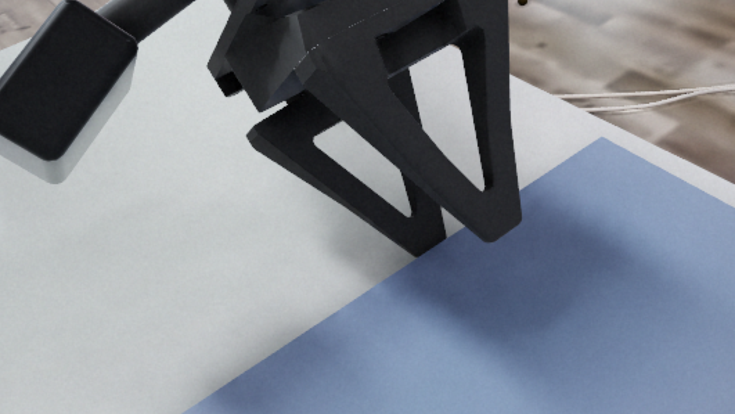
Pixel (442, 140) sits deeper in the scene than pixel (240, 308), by 6 centimeters.
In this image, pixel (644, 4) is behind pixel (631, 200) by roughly 160 centimeters.
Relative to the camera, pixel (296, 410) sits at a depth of 24 centimeters.
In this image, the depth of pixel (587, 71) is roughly 171 centimeters.
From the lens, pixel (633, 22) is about 183 centimeters away.
